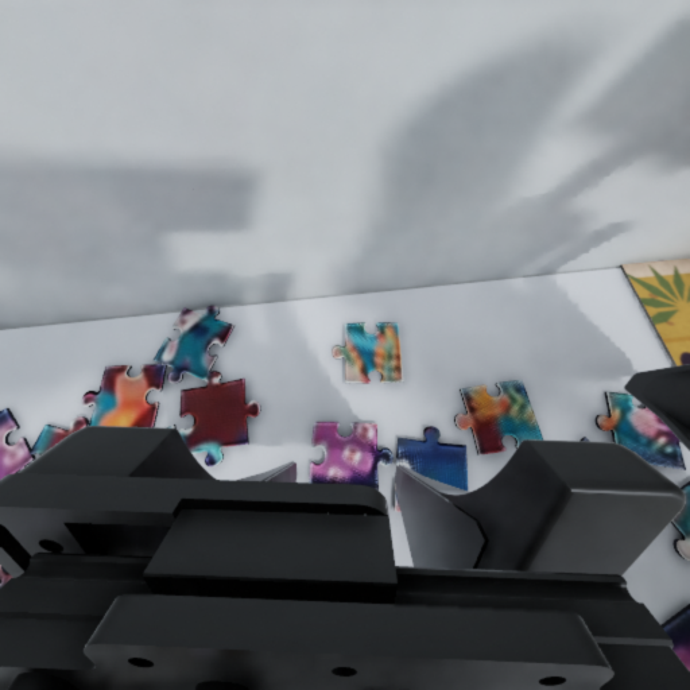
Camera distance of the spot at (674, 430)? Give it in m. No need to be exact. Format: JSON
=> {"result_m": 0.12}
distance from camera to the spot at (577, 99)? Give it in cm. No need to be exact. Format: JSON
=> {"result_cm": 10}
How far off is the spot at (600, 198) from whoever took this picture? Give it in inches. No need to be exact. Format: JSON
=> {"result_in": 6}
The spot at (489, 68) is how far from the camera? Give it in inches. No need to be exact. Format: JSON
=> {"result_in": 3}
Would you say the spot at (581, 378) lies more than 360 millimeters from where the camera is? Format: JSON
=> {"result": false}
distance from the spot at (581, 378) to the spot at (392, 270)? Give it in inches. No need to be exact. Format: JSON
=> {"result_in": 6}
